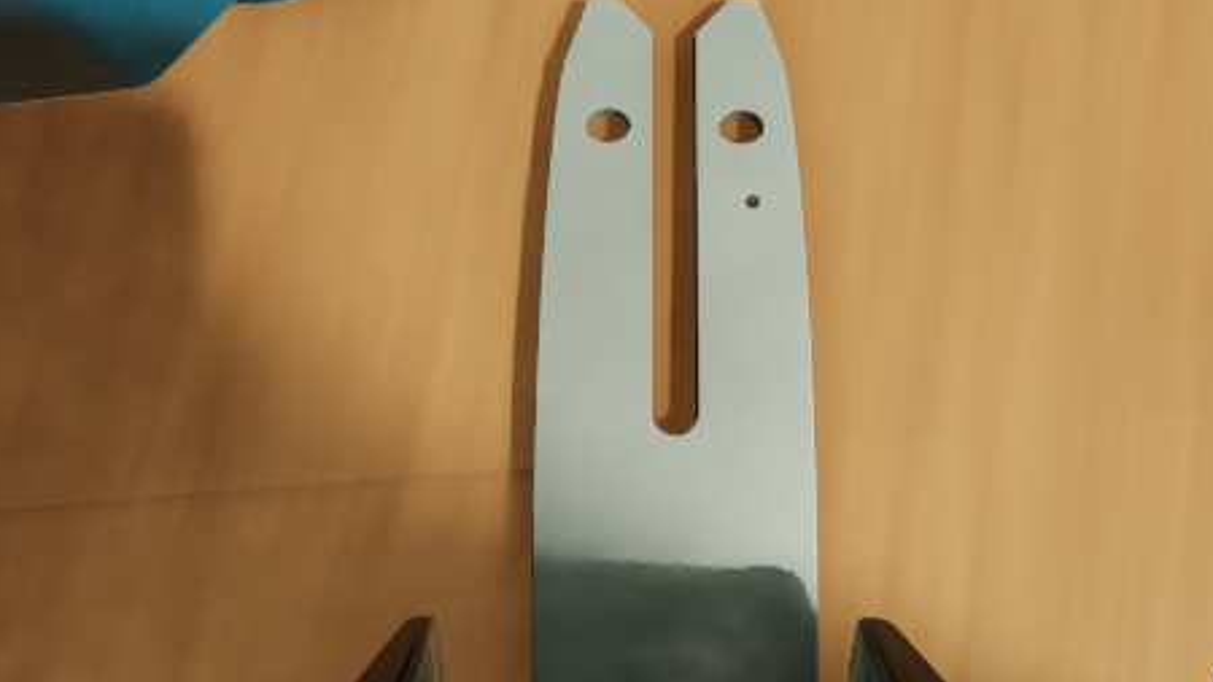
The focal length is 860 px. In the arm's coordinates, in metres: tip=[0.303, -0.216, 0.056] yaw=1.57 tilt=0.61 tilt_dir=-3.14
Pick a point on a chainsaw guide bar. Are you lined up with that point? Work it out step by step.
Chainsaw guide bar: at (640, 537)
Where the gripper would land, going straight down: (640, 640)
Gap right in the picture ≈ 0.001 m
Gap up in the picture ≈ 0.013 m
Picture right, in the arm's axes = (cos(yaw), sin(yaw)) = (cos(1.57), sin(1.57)) = (0.001, 1.000)
Picture up, in the arm's axes = (-sin(yaw), cos(yaw)) = (-1.000, 0.001)
Move = gap right × picture right + gap up × picture up = 0.001 × (0.001, 1.000) + 0.013 × (-1.000, 0.001) = (-0.013, 0.001) m
Goal = tip + move = (0.303, -0.216) + (-0.013, 0.001) = (0.290, -0.215) m
Length of the move = √((-0.013)² + 0.001²) = 0.013 m
Lined up (within 0.02 m)? 0.013 < 0.02, so yes
